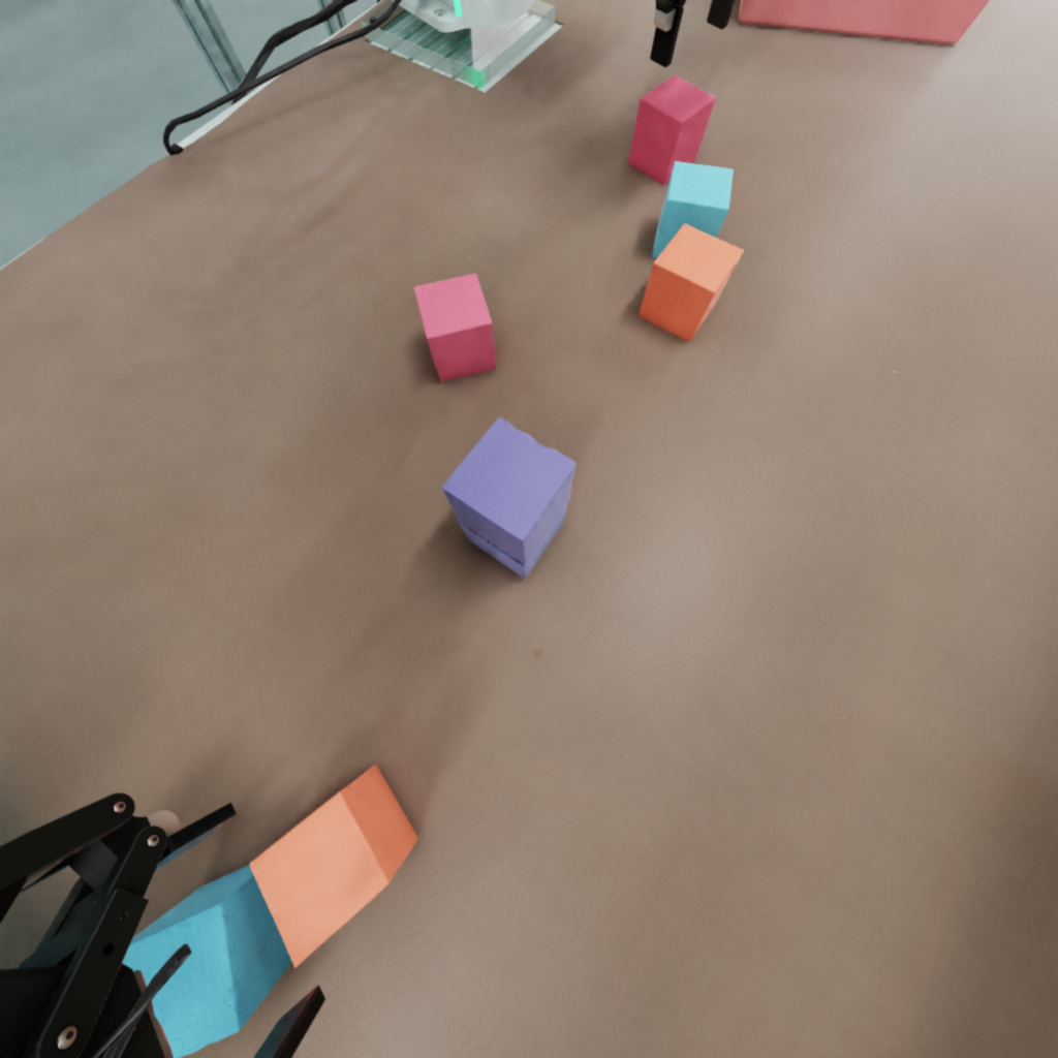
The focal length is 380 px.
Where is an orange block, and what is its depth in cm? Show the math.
Position in the image: (304, 875)
Edge pixels: (300, 822), (366, 905)
Span in pixels = √((366 − 300)² + (905 − 822)²) = 106 px
True span ≈ 6.0 cm
Distance from the camera = focal length × true span / span in pixels = 380 × 6.0 / 106 = 21.5 cm
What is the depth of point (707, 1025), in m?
0.244
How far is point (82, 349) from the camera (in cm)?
40.7
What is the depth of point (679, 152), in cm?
44.4
